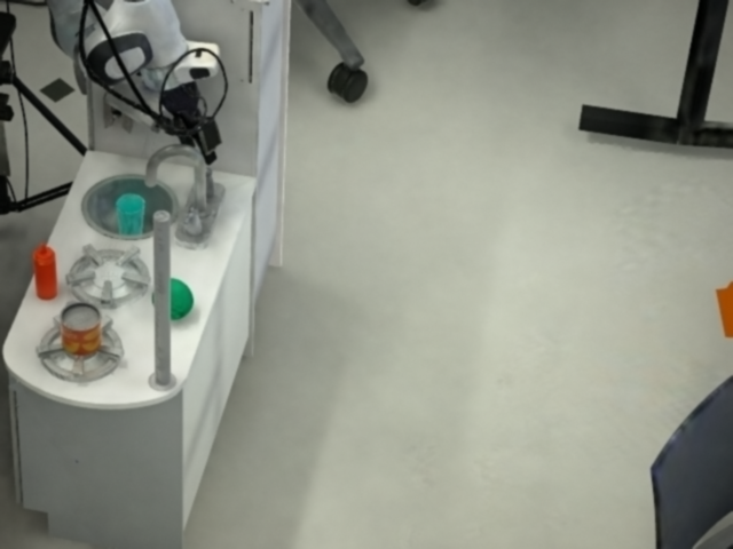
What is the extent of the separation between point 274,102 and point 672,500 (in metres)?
1.30

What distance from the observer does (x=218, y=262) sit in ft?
14.02

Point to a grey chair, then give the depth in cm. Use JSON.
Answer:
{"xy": [348, 81], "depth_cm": 524.9}

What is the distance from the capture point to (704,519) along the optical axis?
372.3cm

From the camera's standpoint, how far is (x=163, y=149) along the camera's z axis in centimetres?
422.8

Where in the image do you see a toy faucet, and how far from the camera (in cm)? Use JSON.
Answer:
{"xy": [186, 151], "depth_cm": 423.2}

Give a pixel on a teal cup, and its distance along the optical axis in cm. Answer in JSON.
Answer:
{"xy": [129, 223], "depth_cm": 435.9}

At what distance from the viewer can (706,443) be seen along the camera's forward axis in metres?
3.63

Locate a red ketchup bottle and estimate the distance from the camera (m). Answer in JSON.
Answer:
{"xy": [45, 287], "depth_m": 4.167}

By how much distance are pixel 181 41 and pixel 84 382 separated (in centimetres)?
57.7

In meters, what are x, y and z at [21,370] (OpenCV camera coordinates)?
(-0.546, 0.151, 4.072)

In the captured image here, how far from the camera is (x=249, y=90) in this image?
14.111 ft

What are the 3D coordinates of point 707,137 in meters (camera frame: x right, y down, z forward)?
(0.686, -0.276, 5.185)

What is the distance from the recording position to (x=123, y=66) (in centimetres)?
403.6

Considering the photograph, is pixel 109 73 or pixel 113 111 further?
pixel 113 111

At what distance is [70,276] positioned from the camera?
4.20 meters

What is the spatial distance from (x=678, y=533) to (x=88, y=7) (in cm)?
130.4

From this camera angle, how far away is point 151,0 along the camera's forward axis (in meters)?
4.09

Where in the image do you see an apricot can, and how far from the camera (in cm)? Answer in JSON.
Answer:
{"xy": [69, 343], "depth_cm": 405.5}

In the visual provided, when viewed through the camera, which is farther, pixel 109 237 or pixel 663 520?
pixel 109 237

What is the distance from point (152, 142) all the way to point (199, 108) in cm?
12.6

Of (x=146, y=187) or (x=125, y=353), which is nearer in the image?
(x=125, y=353)
